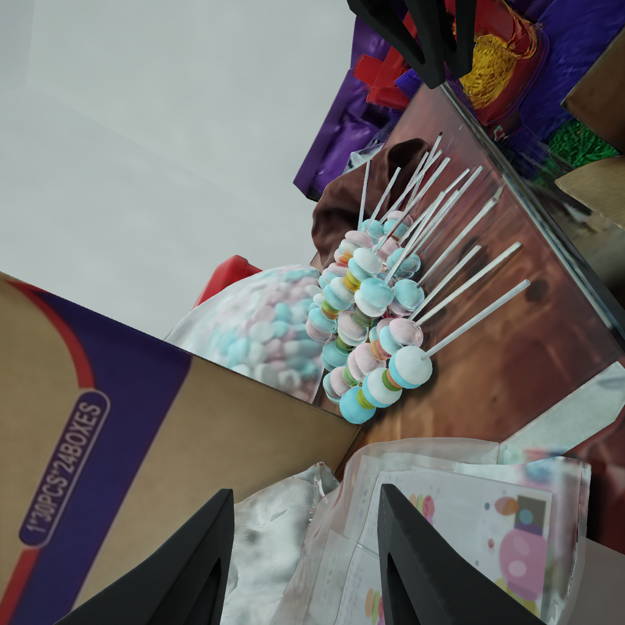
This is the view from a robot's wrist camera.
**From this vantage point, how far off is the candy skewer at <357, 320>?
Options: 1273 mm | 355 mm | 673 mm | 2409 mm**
355 mm

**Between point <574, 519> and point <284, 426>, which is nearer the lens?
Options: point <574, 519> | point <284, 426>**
point <574, 519>

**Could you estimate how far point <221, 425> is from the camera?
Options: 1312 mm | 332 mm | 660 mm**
332 mm

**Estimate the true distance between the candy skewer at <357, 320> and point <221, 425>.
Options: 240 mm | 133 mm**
133 mm

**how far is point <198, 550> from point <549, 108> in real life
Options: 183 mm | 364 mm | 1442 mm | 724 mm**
1442 mm

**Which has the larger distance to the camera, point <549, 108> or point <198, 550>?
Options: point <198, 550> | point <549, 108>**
point <549, 108>

